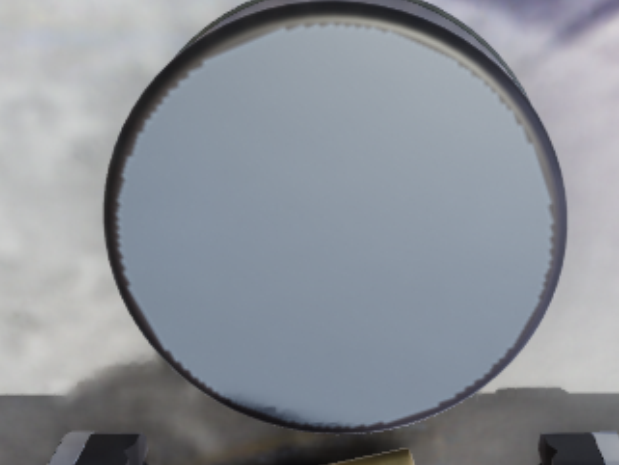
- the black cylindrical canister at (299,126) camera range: 13.0 cm.
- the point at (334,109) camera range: 12.9 cm.
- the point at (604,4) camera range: 14.3 cm.
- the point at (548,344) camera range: 17.0 cm.
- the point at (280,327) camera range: 14.5 cm.
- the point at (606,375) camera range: 17.2 cm.
